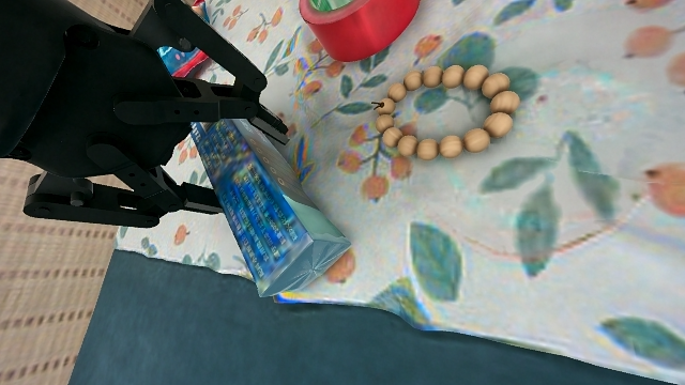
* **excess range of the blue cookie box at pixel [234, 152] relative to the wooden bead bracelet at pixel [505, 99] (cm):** 5.2
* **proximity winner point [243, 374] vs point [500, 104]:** point [500, 104]
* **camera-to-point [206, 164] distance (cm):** 20.0
